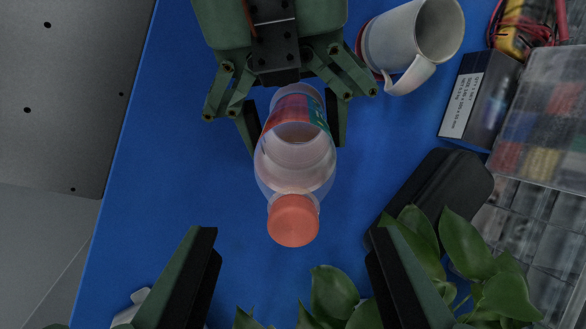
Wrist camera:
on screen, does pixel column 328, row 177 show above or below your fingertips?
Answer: Above.
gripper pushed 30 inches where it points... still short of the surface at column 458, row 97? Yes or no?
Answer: No.
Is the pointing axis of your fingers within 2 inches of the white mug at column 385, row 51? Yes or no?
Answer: No.
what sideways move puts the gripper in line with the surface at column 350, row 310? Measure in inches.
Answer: Right: 2.5 inches.
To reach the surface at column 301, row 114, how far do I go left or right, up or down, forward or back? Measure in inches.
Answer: Right: 0.3 inches; up: 1.1 inches; forward: 4.3 inches.
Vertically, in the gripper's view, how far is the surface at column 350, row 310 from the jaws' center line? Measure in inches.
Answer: Down: 7.6 inches.
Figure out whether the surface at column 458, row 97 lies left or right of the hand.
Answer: Right.
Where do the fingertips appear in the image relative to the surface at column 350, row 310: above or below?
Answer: Above.
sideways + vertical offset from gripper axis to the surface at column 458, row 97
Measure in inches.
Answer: Right: 10.3 inches; down: 0.8 inches.
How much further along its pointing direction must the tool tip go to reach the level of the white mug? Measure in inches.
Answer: 10.7 inches.
